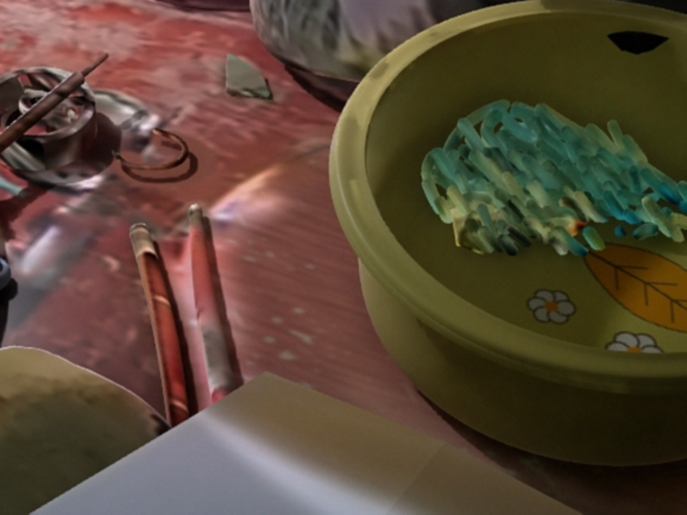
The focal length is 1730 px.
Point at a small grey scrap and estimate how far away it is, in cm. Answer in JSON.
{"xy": [238, 74], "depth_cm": 86.7}
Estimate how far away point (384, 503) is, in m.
0.622
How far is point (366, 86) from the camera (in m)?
0.746
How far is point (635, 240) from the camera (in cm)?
79.2
